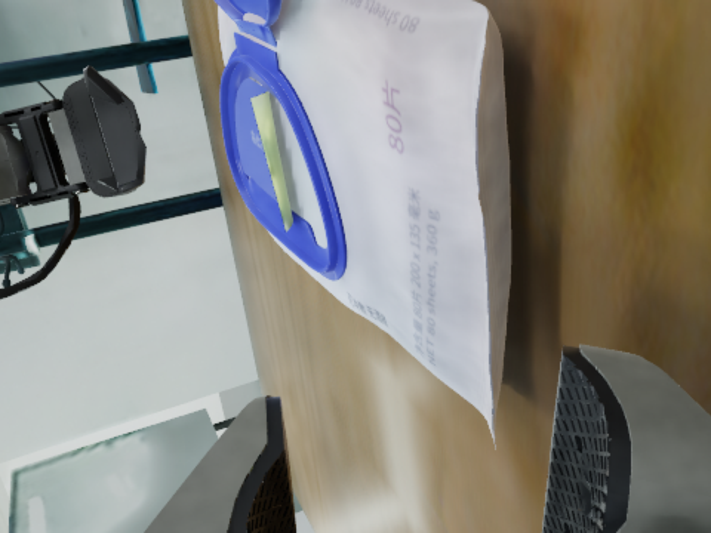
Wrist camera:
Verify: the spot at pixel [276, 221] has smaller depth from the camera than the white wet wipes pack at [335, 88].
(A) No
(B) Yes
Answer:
(A) No
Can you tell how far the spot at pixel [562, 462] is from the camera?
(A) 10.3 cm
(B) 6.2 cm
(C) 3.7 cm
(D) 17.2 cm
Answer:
(A) 10.3 cm
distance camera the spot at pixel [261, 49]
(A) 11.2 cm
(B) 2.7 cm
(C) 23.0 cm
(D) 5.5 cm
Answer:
(C) 23.0 cm
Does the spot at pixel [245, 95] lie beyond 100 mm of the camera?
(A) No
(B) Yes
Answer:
(B) Yes
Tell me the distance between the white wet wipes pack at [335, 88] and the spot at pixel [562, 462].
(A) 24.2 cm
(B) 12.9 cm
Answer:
(B) 12.9 cm
